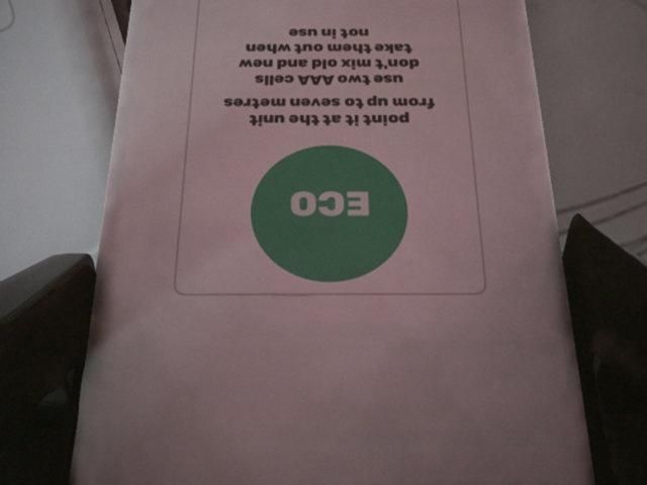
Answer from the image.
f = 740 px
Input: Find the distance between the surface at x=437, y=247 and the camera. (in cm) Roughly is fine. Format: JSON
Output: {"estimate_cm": 8}
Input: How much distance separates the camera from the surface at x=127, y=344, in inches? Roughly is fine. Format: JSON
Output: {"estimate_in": 3}
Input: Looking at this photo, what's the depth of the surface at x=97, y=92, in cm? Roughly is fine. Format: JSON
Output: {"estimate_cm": 13}
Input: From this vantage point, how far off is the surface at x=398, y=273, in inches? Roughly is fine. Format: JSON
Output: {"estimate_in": 3}
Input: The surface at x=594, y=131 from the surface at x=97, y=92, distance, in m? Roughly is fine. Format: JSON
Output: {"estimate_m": 0.09}
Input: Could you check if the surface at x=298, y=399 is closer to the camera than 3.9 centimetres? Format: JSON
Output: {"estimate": false}
